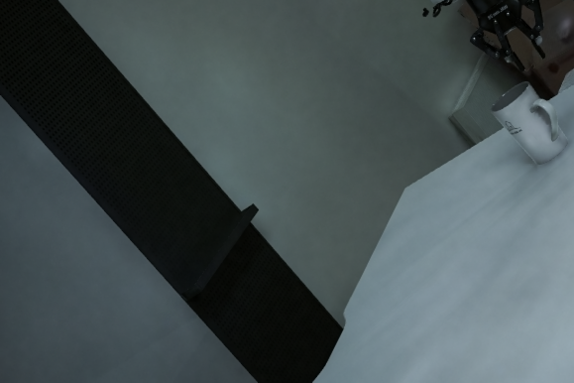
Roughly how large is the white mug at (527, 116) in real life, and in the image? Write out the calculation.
True span ≈ 14.7 cm
Edges: (506, 92), (559, 152)
Apparent span = √((559 − 506)² + (152 − 92)²) = 80 px
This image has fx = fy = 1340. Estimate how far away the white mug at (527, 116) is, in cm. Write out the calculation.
Distance from the camera = focal length × true span ÷ apparent span = 1340 × 14.7 ÷ 80 = 246.2 cm
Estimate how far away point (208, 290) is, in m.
2.624
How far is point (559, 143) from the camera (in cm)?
234.7
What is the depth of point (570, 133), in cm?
239.8
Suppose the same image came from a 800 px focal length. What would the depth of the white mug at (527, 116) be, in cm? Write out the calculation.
Distance from the camera = focal length × true span ÷ apparent span = 800 × 14.7 ÷ 80 = 147.0 cm
